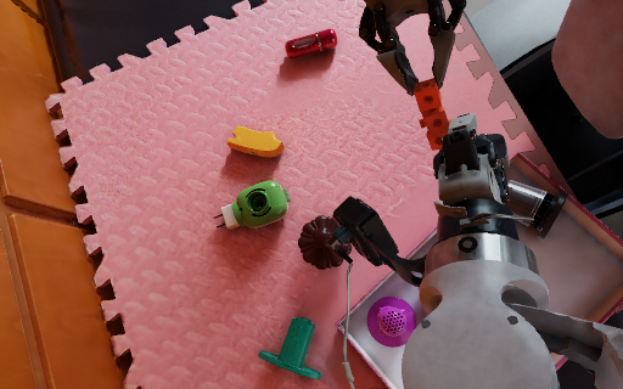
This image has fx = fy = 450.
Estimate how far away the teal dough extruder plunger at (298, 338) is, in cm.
48.2
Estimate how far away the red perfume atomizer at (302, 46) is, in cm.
63.5
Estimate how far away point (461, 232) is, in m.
0.311
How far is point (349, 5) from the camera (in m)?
0.645
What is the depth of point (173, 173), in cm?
61.7
